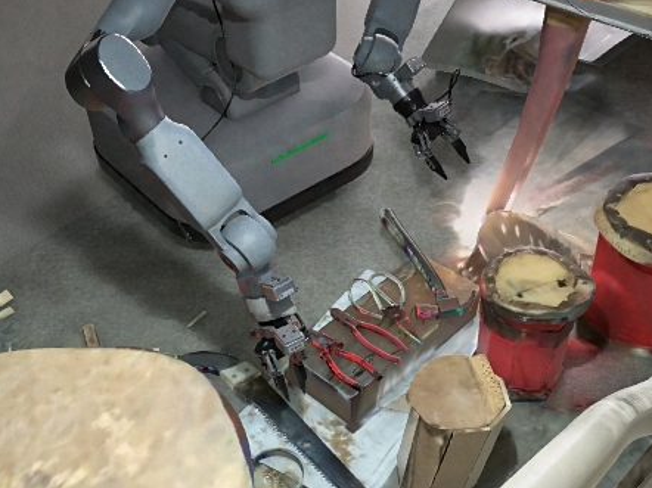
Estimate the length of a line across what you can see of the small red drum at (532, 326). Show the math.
True size ~ 17.6 cm
Opposite edges: (479, 305), (567, 340)
Apparent size = sqrt((567 - 479)**2 + (340 - 305)**2) = 95 px
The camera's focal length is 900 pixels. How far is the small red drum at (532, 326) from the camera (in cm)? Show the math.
Distance from the camera = focal length * true size / apparent size = 900 * 17.6 / 95 = 166.7 cm
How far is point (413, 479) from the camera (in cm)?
160.2
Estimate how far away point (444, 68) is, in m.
2.418
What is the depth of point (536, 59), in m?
2.308
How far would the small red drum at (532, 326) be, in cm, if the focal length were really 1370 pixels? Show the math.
Distance from the camera = focal length * true size / apparent size = 1370 * 17.6 / 95 = 253.8 cm
